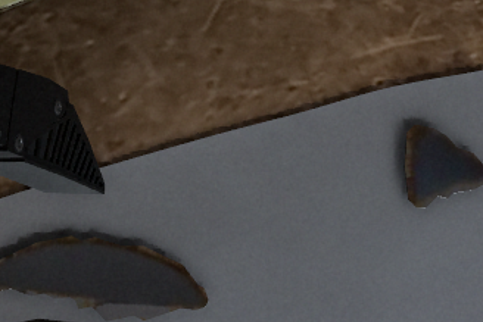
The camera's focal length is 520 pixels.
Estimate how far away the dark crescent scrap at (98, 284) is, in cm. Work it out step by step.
Actual size ≈ 3.4 cm
Opposite edges: (94, 308), (106, 241)
Size in pixels = √((106 − 94)² + (308 − 241)²) = 68 px
Depth = focal length × actual size ÷ size in pixels = 520 × 3.4 ÷ 68 = 26.0 cm
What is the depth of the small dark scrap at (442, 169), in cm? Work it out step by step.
Actual size ≈ 3.7 cm
Opposite edges: (427, 126), (451, 195)
Size in pixels = √((451 − 427)² + (195 − 126)²) = 73 px
Depth = focal length × actual size ÷ size in pixels = 520 × 3.7 ÷ 73 = 26.4 cm
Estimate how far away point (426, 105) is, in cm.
25.7
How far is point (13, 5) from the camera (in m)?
1.06
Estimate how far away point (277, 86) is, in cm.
26.2
